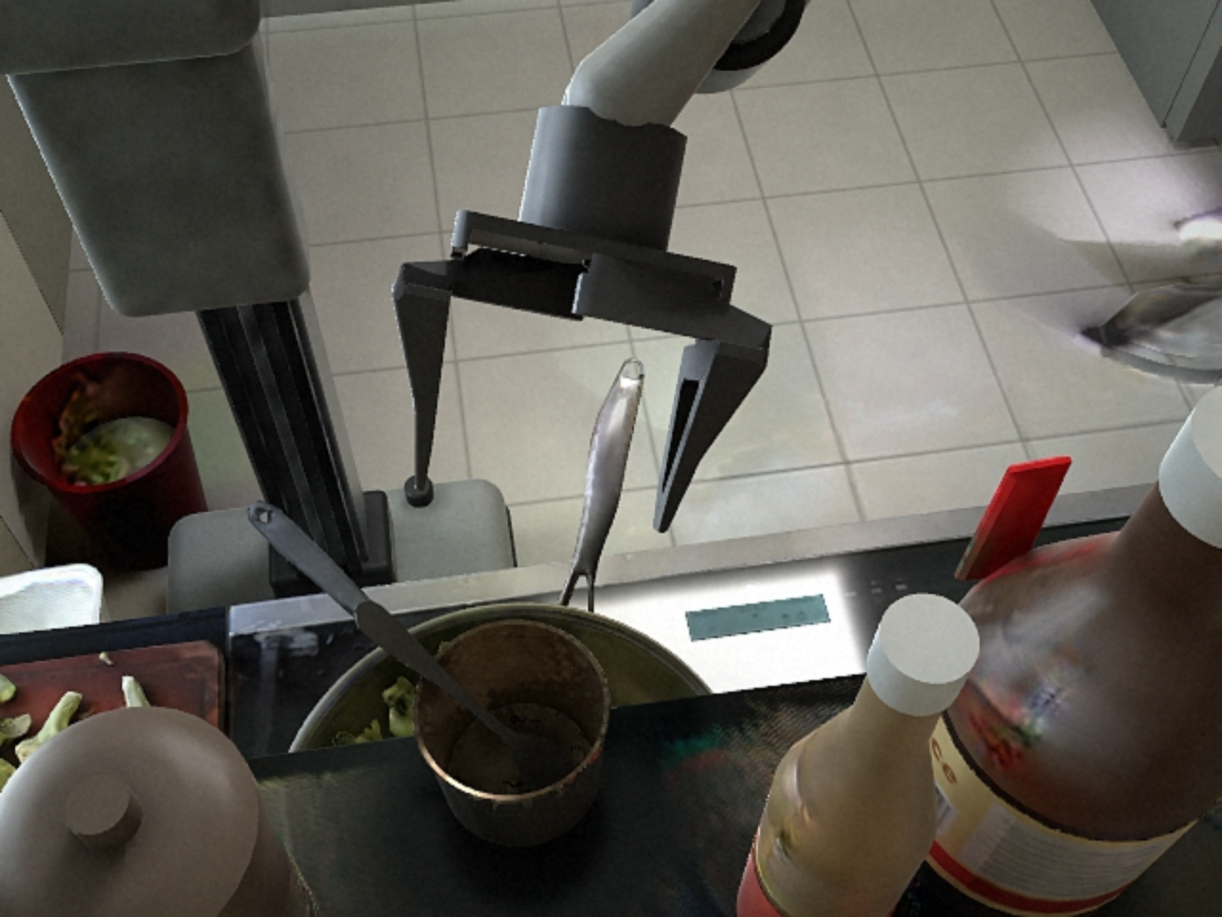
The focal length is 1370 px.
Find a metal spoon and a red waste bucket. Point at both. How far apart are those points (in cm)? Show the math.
Metal spoon: pixel (539, 759), depth ~ 57.8 cm
Red waste bucket: pixel (63, 405), depth ~ 199.2 cm
Offset in the image plane ~ 78.9 cm
Depth offset = 199.2 - 57.8 = 141.4 cm
Straight-line distance = sqrt(offset in the image plane**2 + depth offset**2) = sqrt(78.9**2 + 141.4**2) = 161.9 cm
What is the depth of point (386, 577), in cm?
179.5
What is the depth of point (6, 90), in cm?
208.9
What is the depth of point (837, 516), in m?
2.158
